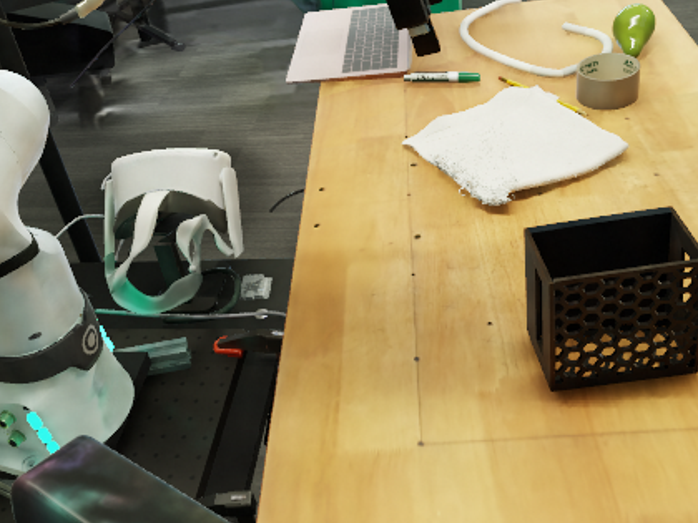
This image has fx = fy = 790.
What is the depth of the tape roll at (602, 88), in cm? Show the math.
Real size ~ 8.3 cm
Opposite edges: (577, 82), (639, 82)
Apparent size = 639 - 577 = 62 px
Depth = focal length * real size / apparent size = 790 * 8.3 / 62 = 105.8 cm
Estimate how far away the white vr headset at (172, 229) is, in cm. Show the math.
Real size ~ 20.8 cm
Opposite edges: (172, 149), (172, 308)
Apparent size = 308 - 149 = 159 px
Depth = focal length * real size / apparent size = 790 * 20.8 / 159 = 103.3 cm
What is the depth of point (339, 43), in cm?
146.9
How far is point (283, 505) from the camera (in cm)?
69.1
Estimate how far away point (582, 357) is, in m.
0.72
